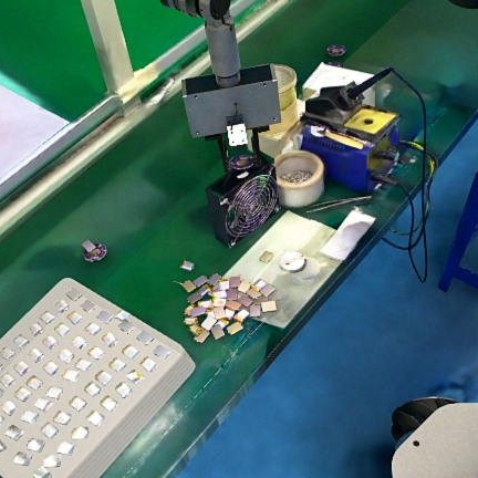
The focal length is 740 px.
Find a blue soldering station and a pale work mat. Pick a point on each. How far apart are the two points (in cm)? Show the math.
Blue soldering station: pixel (346, 159), depth ≈ 134.6 cm
Pale work mat: pixel (295, 231), depth ≈ 133.0 cm
Gap across the image ≈ 16.2 cm
Depth gap = 134.6 - 133.0 = 1.6 cm
Distance = √(gap across the image² + depth gap²) = √(16.2² + 1.6²) = 16.3 cm
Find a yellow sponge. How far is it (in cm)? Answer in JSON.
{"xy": [369, 122], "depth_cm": 135.1}
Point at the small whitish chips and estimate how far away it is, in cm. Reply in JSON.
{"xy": [64, 449], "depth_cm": 103.5}
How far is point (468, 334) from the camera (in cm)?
198.3
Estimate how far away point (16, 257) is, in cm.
140.8
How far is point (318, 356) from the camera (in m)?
2.014
